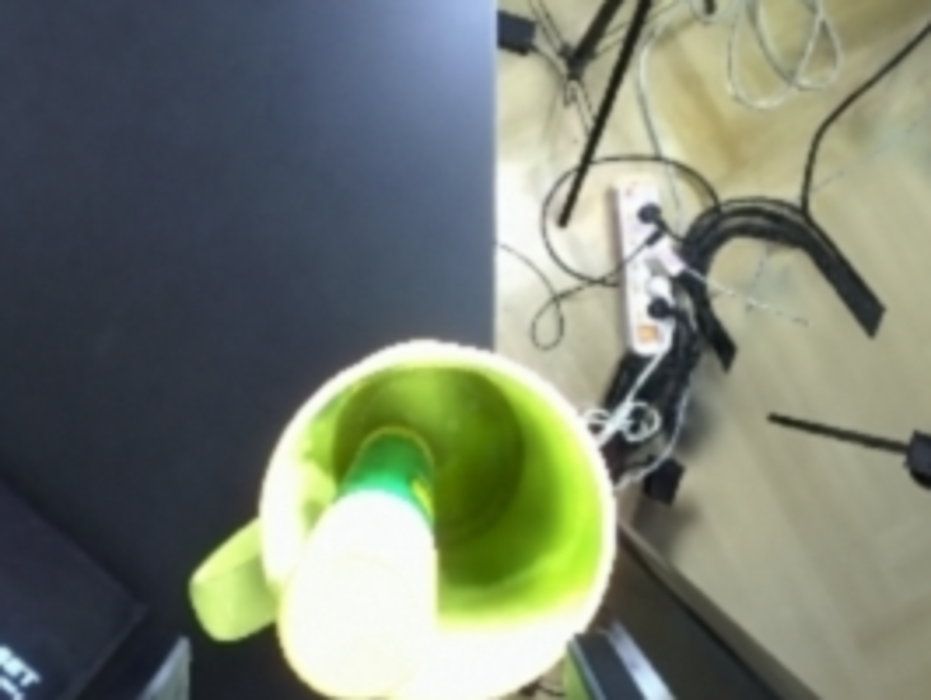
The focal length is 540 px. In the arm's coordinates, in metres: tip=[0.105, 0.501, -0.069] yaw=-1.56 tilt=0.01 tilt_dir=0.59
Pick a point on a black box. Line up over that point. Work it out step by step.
Black box: pixel (29, 635)
Spot straight below the gripper: (381, 658)
Error right in the image ≈ -0.117 m
Error up in the image ≈ -0.036 m, after correcting for the viewing angle (in raw pixels, the point is above the landing spot)
Image right, in the arm's axes = (cos(yaw), sin(yaw)) = (cos(-1.56), sin(-1.56)) = (0.011, -1.000)
Image up, in the arm's axes = (-sin(yaw), cos(yaw)) = (1.000, 0.011)
Move = error right × image right + error up × image up = -0.117 × (0.011, -1.000) + (-0.036) × (1.000, 0.011) = (-0.037, 0.117) m
Target = tip + move = (0.105, 0.501) + (-0.037, 0.117) = (0.068, 0.618) m
Distance to move = √((-0.037)² + 0.117²) = 0.123 m
Lined up already (within 0.02 m)? 0.123 ≥ 0.02, so no
